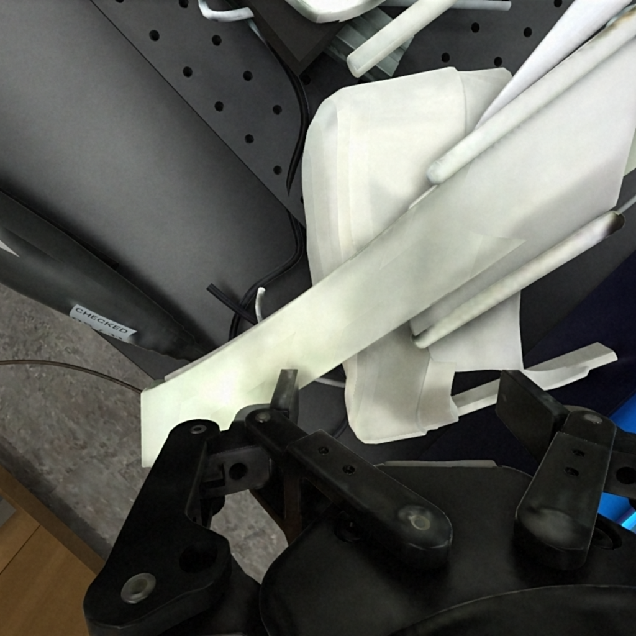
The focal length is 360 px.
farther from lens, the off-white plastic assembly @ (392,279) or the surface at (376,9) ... The surface at (376,9)
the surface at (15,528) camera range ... 92 cm
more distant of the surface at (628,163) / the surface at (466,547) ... The surface at (628,163)
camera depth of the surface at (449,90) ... 15 cm
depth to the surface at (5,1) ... 21 cm
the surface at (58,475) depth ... 108 cm
